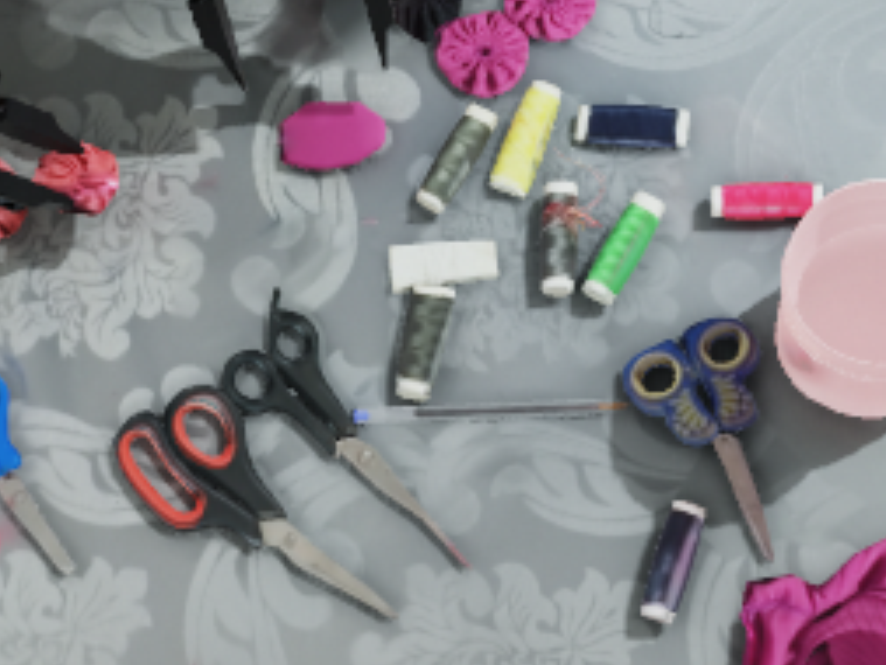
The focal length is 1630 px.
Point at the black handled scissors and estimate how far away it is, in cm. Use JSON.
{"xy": [278, 393], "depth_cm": 84.5}
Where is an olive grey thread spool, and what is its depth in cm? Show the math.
Pixel: (457, 145)
Edge pixels: (426, 205), (486, 110)
Size in the image = sqrt((486 - 426)^2 + (205 - 110)^2) = 112 px
Real size ≈ 6.0 cm
Distance = focal length * real size / size in the image = 1630 * 6.0 / 112 = 87.3 cm
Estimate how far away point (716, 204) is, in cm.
84.1
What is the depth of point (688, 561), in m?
0.797
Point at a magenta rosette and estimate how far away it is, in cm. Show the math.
Pixel: (330, 138)
Edge pixels: (277, 134), (384, 134)
Size in the image = 384 - 277 = 107 px
Real size ≈ 5.8 cm
Distance = focal length * real size / size in the image = 1630 * 5.8 / 107 = 88.4 cm
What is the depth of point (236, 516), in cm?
83.0
